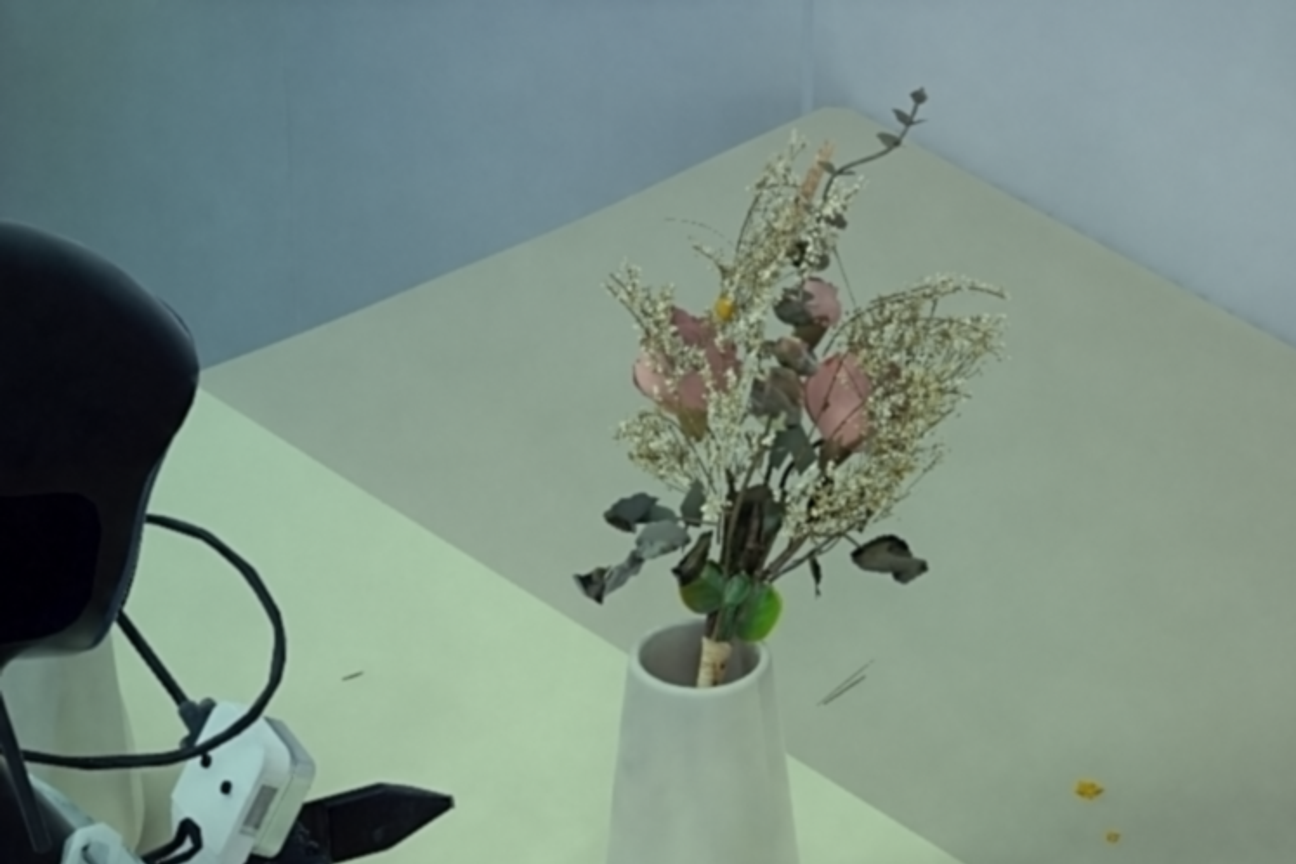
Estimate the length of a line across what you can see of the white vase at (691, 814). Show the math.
Actual span ~ 7.1 cm
Edge pixels: (610, 807), (794, 825)
Apparent span = sqrt((794 - 610)**2 + (825 - 807)**2) = 185 px
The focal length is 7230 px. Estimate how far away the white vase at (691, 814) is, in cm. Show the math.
Depth = focal length * actual span / apparent span = 7230 * 7.1 / 185 = 277.5 cm
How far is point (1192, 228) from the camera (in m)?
3.27
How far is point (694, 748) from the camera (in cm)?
274.1
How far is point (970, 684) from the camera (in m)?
2.99
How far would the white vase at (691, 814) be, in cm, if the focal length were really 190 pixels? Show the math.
Depth = focal length * actual span / apparent span = 190 * 7.1 / 185 = 7.3 cm
